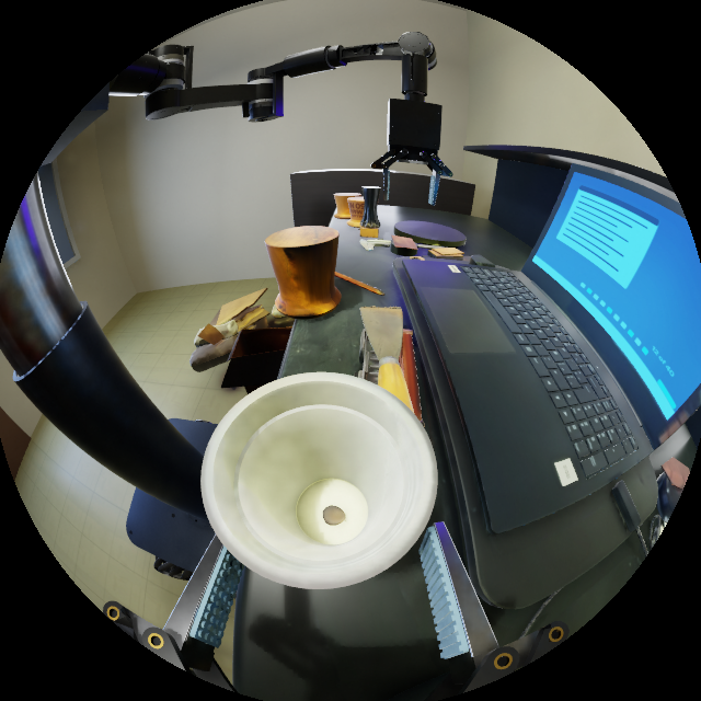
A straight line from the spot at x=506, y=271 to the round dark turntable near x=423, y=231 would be 0.268 m long.
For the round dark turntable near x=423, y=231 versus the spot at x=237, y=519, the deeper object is the round dark turntable near x=423, y=231.
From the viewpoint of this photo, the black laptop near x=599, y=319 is 0.204 m away.
